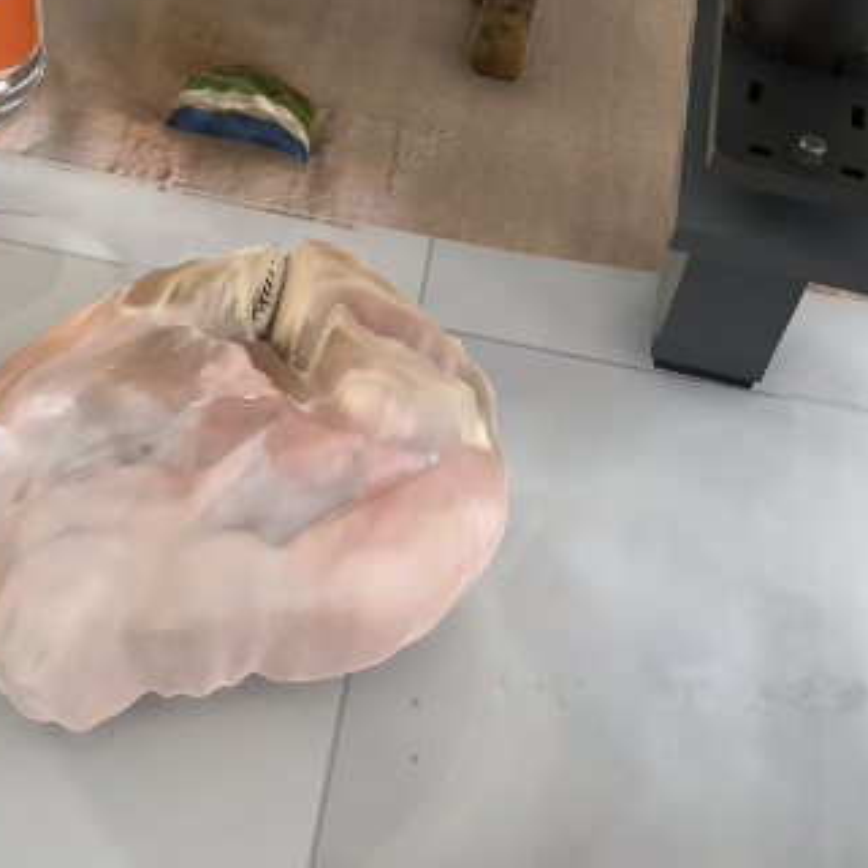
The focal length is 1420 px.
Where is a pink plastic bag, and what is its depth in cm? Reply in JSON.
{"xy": [136, 560], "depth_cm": 45.9}
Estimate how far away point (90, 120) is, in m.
0.749
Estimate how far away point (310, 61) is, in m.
0.814
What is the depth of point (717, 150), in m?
0.517
